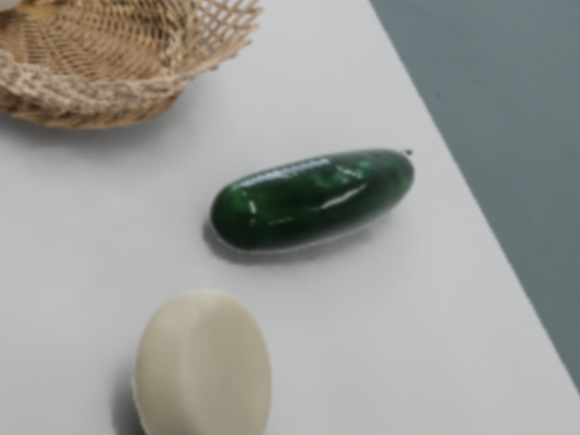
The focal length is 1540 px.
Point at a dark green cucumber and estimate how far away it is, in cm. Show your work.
Position in the image: (291, 206)
Opposite edges: (303, 159), (324, 240)
Apparent span = sqrt((324 - 303)^2 + (240 - 159)^2) = 84 px
Actual span: about 4.4 cm
Depth = focal length * actual span / apparent span = 1540 * 4.4 / 84 = 80.7 cm
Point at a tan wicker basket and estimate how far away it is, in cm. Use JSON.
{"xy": [90, 36], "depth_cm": 82.6}
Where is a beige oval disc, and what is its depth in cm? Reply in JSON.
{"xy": [218, 363], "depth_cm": 65.6}
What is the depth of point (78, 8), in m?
0.842
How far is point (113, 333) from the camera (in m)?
0.709
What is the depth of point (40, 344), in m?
0.680
